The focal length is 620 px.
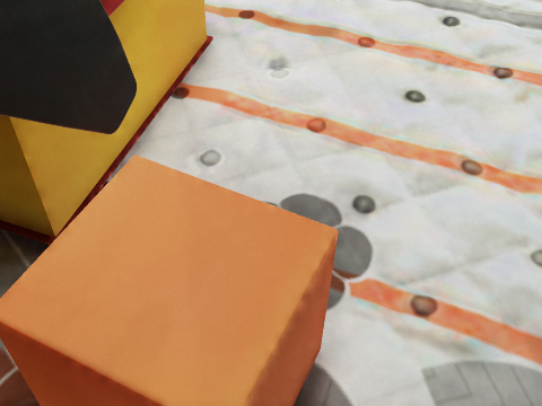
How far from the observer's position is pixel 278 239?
0.475 ft

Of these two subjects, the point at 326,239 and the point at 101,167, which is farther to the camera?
the point at 101,167

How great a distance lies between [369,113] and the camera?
26.7 centimetres

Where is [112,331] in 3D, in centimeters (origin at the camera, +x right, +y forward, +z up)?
(-3.3, 12.7, -2.7)

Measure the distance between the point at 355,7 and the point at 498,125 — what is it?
109mm

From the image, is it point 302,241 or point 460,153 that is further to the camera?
point 460,153

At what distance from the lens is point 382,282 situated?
0.681 ft

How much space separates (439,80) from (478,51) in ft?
0.11

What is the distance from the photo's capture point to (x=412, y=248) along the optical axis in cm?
21.7

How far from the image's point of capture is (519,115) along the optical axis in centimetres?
26.6

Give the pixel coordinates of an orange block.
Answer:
(150, 311)

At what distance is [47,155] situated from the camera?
0.645 ft

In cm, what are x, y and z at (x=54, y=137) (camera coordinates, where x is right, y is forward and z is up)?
(-7.0, 19.8, 2.1)

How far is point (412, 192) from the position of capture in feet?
0.77

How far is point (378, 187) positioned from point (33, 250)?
129 millimetres

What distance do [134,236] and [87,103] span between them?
4.9 centimetres

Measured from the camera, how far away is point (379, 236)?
8.65 inches

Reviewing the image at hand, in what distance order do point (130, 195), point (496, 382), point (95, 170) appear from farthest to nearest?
point (95, 170) → point (496, 382) → point (130, 195)
